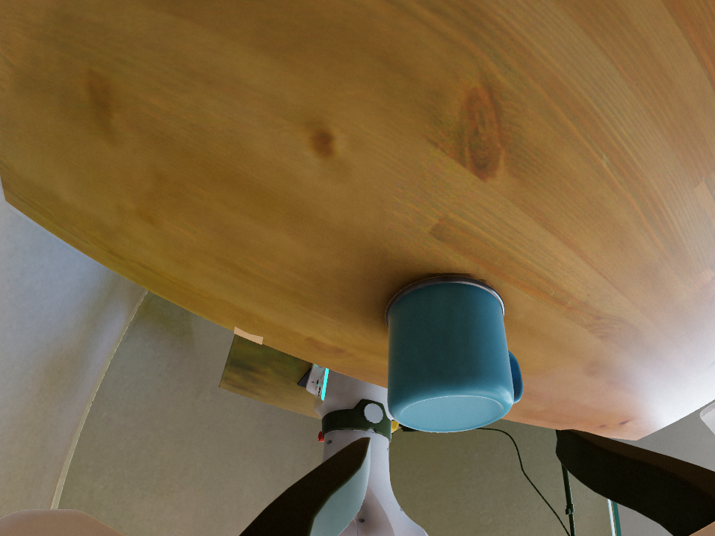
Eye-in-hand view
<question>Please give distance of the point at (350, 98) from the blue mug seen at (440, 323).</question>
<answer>Around 13 cm, point to point.</answer>
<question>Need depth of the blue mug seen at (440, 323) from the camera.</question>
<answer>It's roughly 20 cm from the lens.</answer>
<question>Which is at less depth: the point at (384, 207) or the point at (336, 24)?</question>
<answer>The point at (336, 24) is nearer.</answer>
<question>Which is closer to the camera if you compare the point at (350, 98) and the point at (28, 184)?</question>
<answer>The point at (350, 98) is closer.</answer>
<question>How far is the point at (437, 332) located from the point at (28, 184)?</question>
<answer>I get 36 cm.</answer>
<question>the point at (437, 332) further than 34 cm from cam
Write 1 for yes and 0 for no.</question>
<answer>0</answer>
